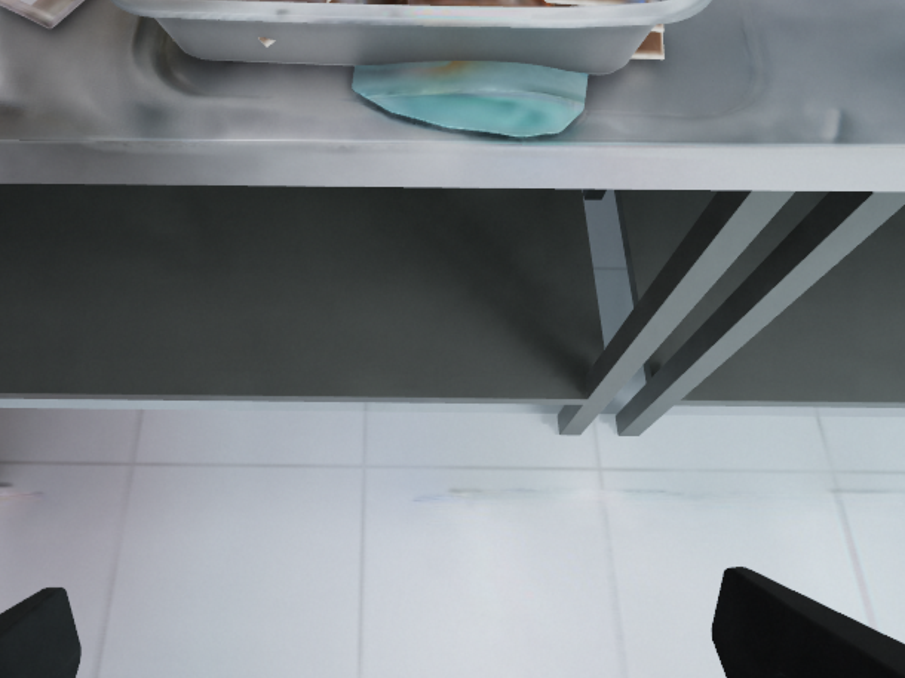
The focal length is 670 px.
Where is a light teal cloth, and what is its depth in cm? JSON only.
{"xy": [518, 88], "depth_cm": 37.2}
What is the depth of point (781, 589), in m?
0.091
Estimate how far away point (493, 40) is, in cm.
36.0
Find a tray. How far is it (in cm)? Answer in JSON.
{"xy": [580, 46], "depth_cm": 36.2}
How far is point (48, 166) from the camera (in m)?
0.392
